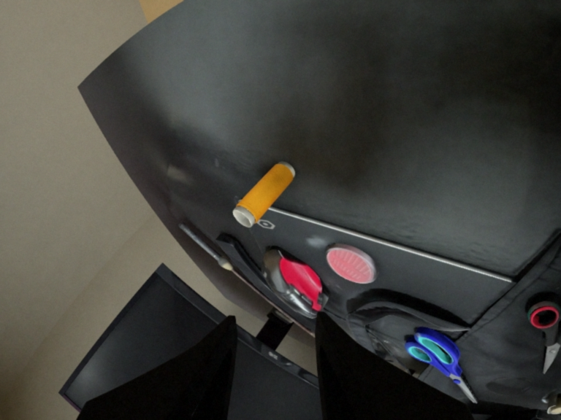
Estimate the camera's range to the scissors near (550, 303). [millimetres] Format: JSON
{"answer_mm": 99}
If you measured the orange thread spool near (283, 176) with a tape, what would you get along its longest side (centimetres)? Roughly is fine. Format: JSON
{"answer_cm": 6}
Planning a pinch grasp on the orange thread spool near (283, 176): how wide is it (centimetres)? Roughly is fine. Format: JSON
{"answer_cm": 2}
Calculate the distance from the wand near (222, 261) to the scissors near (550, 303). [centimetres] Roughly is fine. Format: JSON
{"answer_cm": 46}
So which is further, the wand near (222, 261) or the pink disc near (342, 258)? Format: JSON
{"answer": "wand"}
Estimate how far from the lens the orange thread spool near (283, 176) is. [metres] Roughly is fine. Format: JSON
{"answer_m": 0.19}
